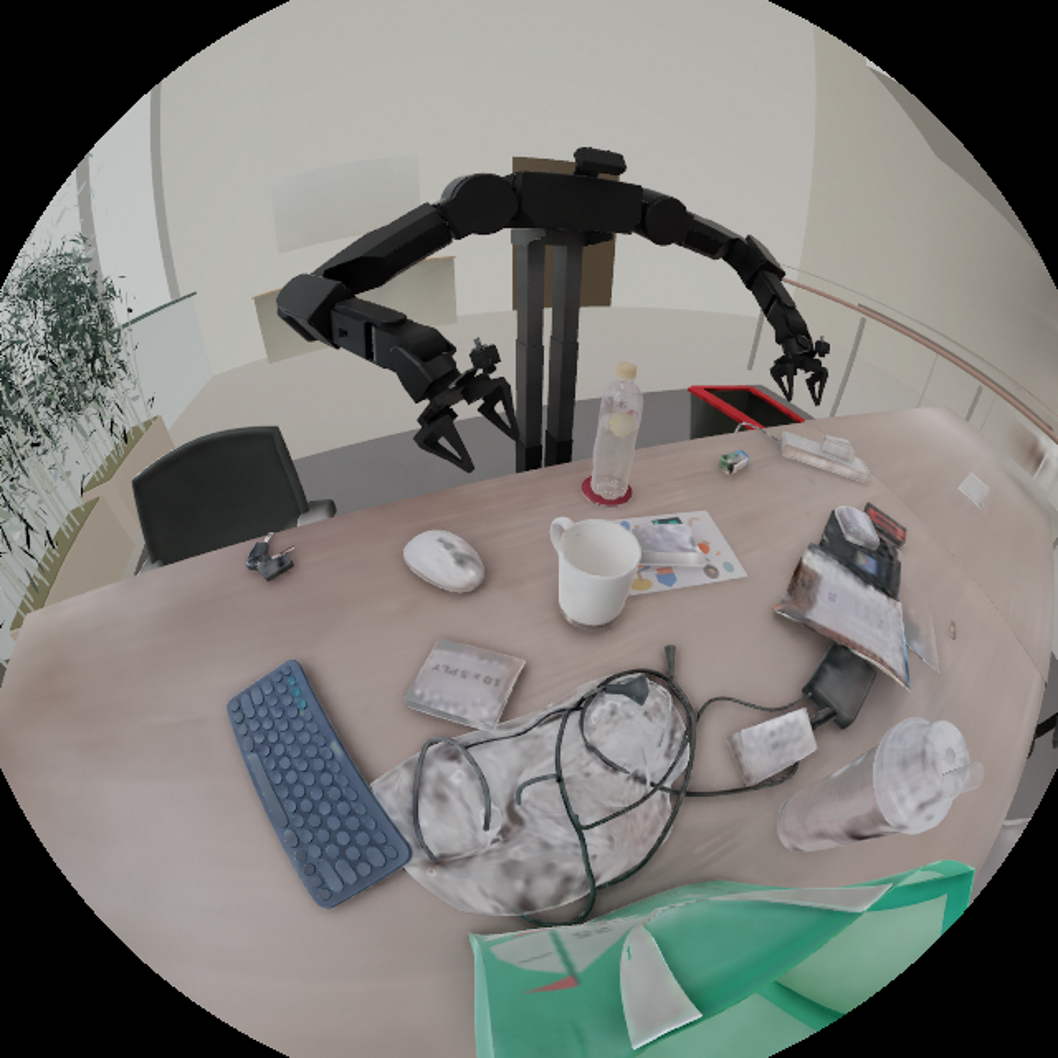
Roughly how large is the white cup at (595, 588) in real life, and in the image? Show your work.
Real span ≈ 13.0 cm
Endpoints: (595, 519), (595, 629)
Apparent span = 629 − 519 = 110 px
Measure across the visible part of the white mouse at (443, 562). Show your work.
Real span ≈ 7.5 cm
Endpoints: (433, 584), (457, 535)
Apparent span = √((457 − 433)² + (584 − 535)²) = 55 px
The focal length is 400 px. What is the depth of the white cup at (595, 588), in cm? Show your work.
Distance = focal length × real span / apparent span = 400 × 13.0 / 110 = 47.3 cm
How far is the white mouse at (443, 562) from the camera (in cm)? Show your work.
Distance = focal length × real span / apparent span = 400 × 7.5 / 55 = 54.5 cm
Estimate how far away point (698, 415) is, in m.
1.58
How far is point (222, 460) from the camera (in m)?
0.65
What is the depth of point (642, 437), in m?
2.32
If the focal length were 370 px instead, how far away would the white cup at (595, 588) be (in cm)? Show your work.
Distance = focal length × real span / apparent span = 370 × 13.0 / 110 = 43.7 cm
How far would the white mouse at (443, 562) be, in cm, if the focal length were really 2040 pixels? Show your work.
Distance = focal length × real span / apparent span = 2040 × 7.5 / 55 = 278.2 cm
